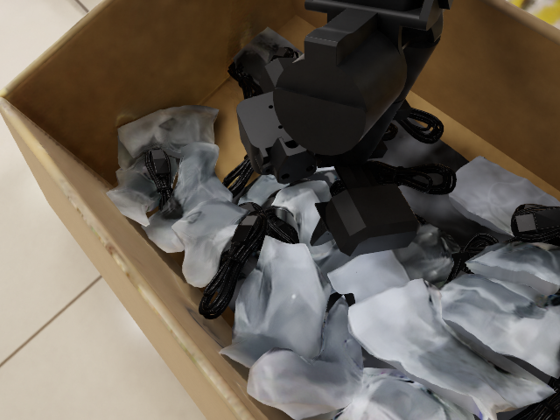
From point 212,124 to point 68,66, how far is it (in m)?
0.163

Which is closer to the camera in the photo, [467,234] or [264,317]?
[264,317]

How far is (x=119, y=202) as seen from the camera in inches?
21.89

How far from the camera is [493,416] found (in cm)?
33.8

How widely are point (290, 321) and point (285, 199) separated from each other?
123 millimetres

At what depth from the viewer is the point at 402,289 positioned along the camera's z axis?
419 mm

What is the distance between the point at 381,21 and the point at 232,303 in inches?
11.18

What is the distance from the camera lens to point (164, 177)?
591 mm

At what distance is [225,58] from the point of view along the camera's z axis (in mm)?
662

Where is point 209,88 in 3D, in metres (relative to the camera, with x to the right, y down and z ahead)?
(-0.082, -0.141, 0.676)

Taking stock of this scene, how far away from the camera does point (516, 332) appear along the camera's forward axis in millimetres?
384

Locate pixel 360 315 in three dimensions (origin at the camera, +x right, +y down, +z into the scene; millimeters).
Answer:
(57, 75, 411)

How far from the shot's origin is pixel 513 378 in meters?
0.382

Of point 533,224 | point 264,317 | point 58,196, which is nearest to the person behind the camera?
point 533,224

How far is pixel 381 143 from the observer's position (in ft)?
1.460

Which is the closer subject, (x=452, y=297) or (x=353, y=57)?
(x=353, y=57)

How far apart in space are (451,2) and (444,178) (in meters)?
0.170
